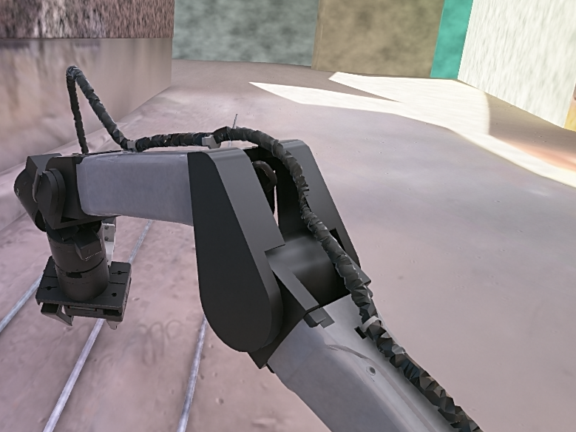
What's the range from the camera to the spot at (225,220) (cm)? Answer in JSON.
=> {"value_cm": 30.8}
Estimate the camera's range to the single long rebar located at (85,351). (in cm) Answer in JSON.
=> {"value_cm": 62.2}
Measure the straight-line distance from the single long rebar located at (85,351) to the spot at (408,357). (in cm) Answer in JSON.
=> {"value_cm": 45.8}
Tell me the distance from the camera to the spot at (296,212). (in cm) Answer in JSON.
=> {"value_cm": 37.7}
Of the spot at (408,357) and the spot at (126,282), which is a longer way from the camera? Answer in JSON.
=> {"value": "spot at (126,282)"}
